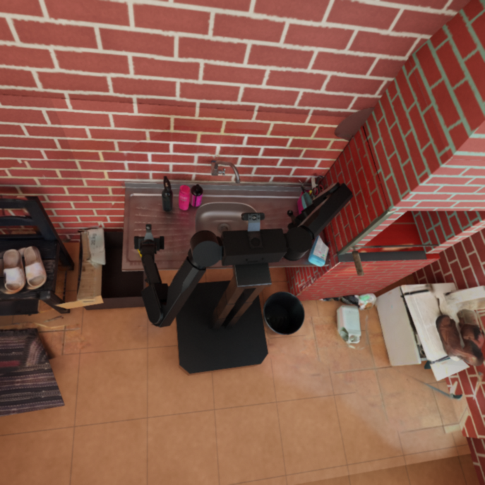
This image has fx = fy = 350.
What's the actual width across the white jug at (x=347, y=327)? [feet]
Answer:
0.6 feet.
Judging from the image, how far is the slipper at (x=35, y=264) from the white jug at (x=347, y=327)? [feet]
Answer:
7.3 feet.
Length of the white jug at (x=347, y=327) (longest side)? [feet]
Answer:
1.0 feet.
